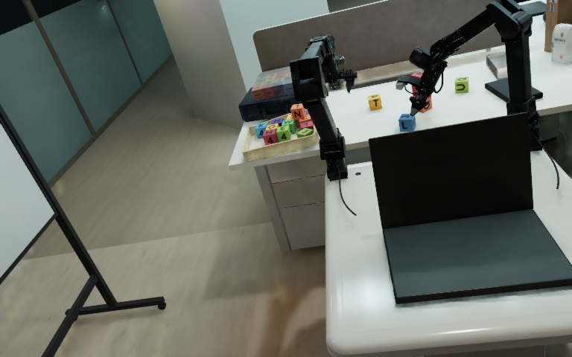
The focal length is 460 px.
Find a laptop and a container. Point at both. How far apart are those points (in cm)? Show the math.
Laptop: at (436, 181), depth: about 117.9 cm
Container: at (257, 151), depth: about 181.7 cm
Gap in the image plane: about 50.7 cm
Depth gap = 181.7 - 117.9 = 63.8 cm
Straight-line distance = sqrt(gap in the image plane^2 + depth gap^2) = sqrt(50.7^2 + 63.8^2) = 81.5 cm
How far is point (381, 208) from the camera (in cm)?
121.7
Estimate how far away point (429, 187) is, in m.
1.185
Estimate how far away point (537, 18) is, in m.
2.453
